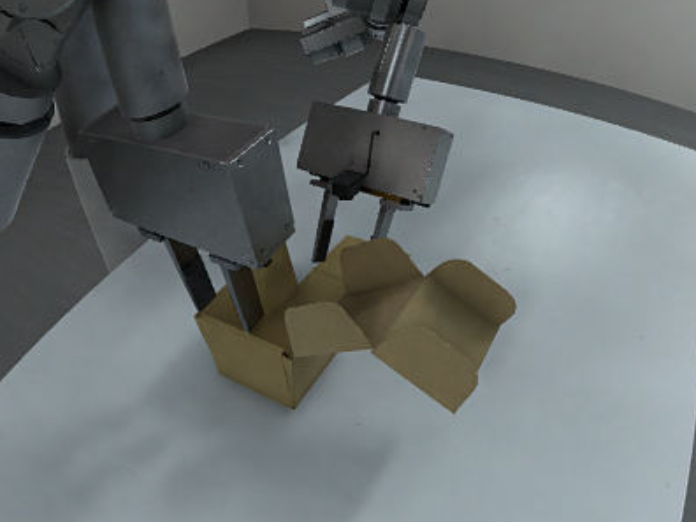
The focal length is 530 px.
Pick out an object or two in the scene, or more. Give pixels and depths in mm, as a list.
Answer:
- brown cardboard box (311, 324): 411 mm

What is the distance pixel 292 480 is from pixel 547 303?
14.09 inches

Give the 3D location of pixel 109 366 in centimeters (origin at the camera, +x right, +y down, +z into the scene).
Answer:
(-28.1, 11.3, 57.2)

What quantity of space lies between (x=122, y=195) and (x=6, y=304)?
6.484ft

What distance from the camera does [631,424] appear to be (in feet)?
1.492

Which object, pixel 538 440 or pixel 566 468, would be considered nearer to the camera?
pixel 566 468

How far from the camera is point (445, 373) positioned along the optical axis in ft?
1.212

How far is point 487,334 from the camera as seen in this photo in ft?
1.406

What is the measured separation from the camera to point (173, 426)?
504 millimetres

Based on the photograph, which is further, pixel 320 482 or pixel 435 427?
pixel 435 427

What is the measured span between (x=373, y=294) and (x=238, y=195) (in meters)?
0.199

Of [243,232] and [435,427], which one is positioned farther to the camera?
[435,427]

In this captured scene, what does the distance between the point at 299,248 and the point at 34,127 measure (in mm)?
448

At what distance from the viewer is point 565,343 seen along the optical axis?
54.6 cm

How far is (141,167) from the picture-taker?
344 millimetres

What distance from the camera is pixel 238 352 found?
497 mm

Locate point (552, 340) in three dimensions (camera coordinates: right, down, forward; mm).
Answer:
(226, 86, 552)

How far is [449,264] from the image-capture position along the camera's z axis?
42.5cm
